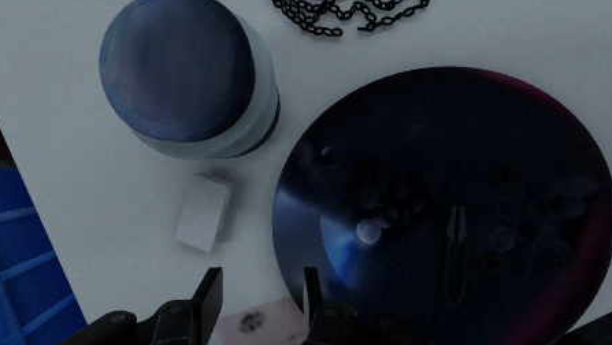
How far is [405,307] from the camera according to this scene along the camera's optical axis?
0.810 ft

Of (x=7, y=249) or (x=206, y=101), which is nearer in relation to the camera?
(x=206, y=101)

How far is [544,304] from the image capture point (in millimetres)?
250

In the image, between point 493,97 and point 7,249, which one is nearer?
point 493,97

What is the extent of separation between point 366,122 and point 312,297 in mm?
147

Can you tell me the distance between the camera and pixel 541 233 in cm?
24.6

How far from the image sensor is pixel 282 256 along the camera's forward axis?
0.731 ft

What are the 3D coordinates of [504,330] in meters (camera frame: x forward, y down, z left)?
(0.250, 0.119, -0.150)

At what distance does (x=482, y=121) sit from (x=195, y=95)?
22.5 cm

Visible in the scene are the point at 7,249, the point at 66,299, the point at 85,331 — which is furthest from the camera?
the point at 66,299

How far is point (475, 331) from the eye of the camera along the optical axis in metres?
0.252

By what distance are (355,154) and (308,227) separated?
7.0cm

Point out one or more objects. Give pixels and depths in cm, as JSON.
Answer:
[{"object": "cylindrical container", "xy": [180, 37], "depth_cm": 10.5}, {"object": "small white box", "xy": [208, 188], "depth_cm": 20.9}, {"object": "small thread snips", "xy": [464, 248], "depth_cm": 23.9}, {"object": "red rimmed dark dish", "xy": [412, 104], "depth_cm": 23.1}]

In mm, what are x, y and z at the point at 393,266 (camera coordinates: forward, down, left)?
(243, 72, -67)

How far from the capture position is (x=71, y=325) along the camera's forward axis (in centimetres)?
63.2

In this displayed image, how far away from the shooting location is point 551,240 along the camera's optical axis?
0.812 feet

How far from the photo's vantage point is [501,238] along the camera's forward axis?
0.245m

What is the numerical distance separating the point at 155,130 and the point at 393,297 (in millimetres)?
220
